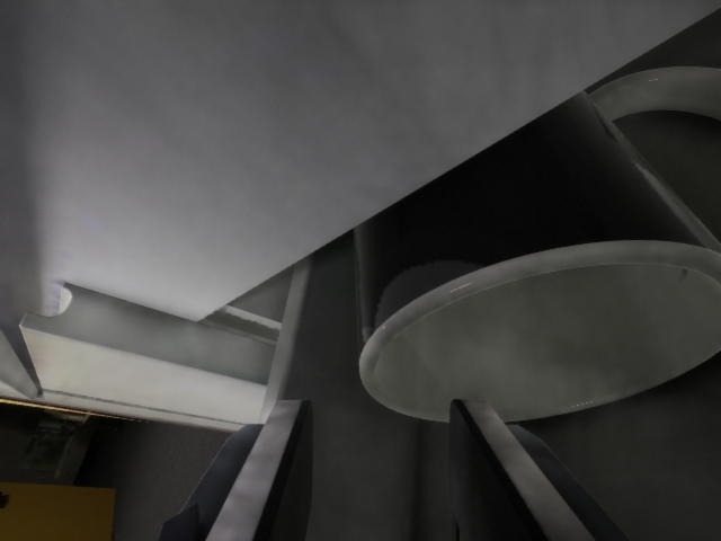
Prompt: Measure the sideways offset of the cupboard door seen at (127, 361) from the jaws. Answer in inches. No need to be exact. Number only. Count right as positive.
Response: -4

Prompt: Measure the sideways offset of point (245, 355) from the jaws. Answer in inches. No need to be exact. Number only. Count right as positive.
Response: -2

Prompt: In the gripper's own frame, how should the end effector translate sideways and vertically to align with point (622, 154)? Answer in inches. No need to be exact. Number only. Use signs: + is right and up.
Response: (2, 2)

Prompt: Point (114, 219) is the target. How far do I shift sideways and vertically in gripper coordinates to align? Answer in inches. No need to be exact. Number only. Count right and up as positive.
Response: (-2, 2)

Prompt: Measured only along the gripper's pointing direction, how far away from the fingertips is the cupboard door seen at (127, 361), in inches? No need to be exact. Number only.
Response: 3

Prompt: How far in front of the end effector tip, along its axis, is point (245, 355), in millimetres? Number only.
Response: 84

